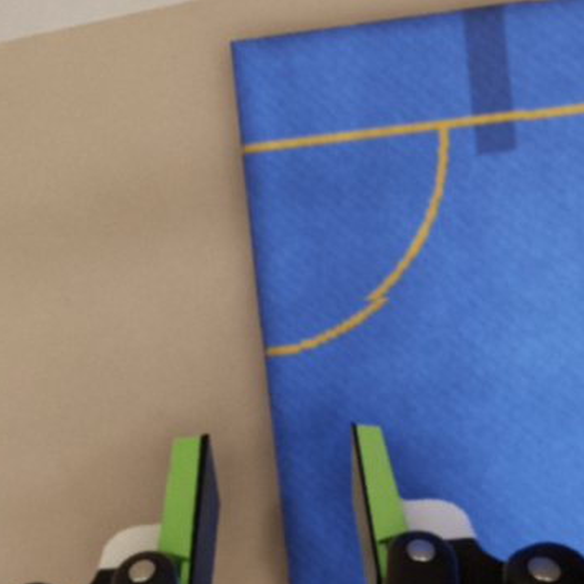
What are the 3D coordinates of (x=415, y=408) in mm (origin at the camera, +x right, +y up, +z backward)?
(33, -32, -177)

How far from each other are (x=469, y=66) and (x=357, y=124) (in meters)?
0.033

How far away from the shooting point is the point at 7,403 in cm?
18.4

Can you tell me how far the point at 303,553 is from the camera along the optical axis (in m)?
0.179

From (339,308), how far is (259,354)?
0.027m

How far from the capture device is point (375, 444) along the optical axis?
0.476ft

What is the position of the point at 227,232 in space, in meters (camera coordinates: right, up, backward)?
(-0.019, 0.017, -0.181)

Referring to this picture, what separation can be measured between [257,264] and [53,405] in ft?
0.243

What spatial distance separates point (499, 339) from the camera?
176 mm

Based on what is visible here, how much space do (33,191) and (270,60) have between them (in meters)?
0.078

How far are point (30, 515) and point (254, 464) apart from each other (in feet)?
0.226

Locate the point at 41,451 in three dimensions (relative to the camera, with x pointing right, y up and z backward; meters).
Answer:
(-0.074, -0.047, -0.184)

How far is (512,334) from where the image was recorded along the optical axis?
0.176 m

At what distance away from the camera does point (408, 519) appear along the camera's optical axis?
0.416 ft

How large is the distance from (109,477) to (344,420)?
71mm

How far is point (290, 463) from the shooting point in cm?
17.8

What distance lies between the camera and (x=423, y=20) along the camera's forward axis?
0.571ft

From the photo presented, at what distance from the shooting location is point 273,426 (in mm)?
179
